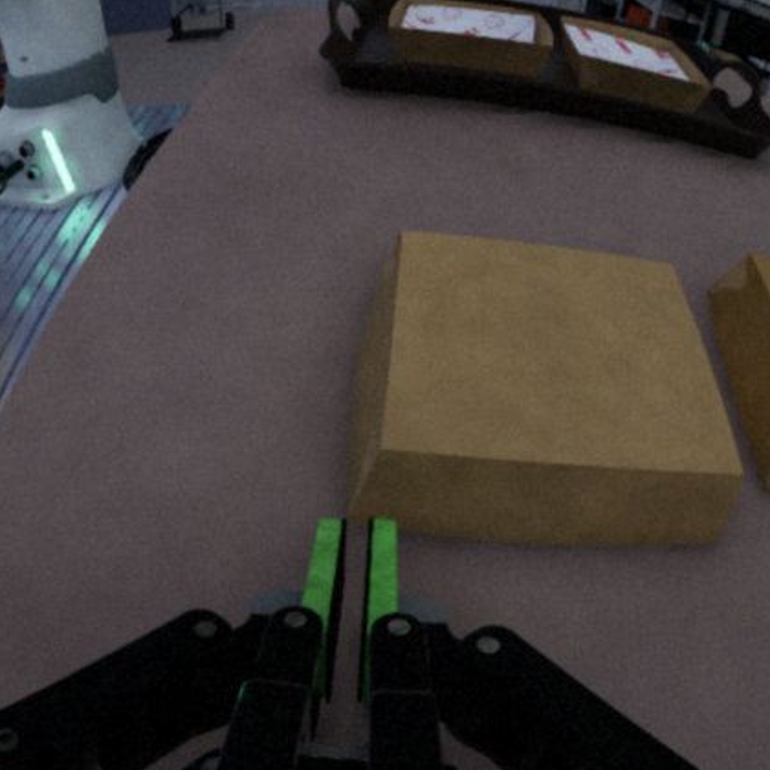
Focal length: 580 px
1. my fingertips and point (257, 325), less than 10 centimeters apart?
no
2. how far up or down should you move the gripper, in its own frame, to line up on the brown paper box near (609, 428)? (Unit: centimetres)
up: 2.9 centimeters
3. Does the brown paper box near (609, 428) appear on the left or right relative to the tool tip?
right
